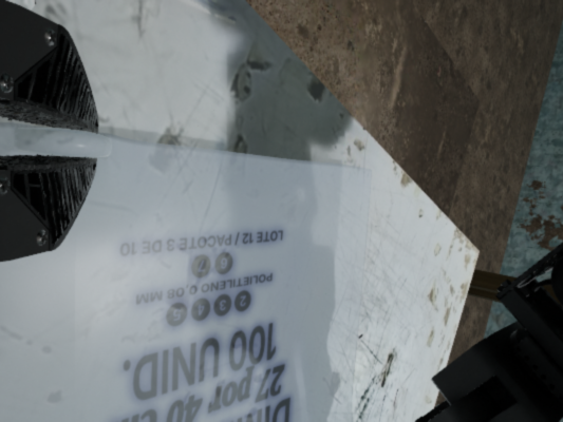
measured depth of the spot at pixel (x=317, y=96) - 357 mm.
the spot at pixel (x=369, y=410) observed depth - 463 mm.
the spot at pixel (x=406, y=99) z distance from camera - 1873 mm.
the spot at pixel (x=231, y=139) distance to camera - 303 mm.
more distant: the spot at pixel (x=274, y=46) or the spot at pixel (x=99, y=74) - The spot at pixel (x=274, y=46).
